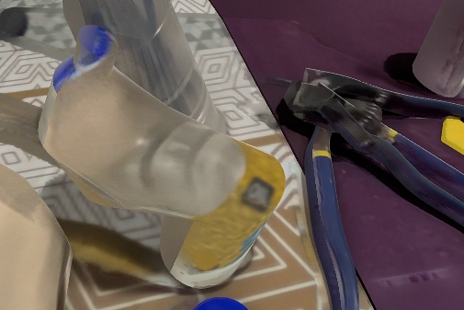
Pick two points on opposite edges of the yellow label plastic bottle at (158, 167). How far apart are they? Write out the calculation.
Real size ≈ 13.1 cm
Edges: (50, 85), (255, 240)
Size in the image = √((255 - 50)² + (240 - 85)²) = 257 px
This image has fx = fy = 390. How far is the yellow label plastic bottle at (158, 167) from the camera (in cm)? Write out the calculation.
Distance from the camera = focal length × real size / size in the image = 390 × 13.1 / 257 = 19.9 cm
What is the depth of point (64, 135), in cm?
20.0
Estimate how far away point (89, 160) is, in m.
0.20
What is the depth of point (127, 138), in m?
0.20
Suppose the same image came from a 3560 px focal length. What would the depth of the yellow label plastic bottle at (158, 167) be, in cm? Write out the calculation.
Distance from the camera = focal length × real size / size in the image = 3560 × 13.1 / 257 = 181.5 cm
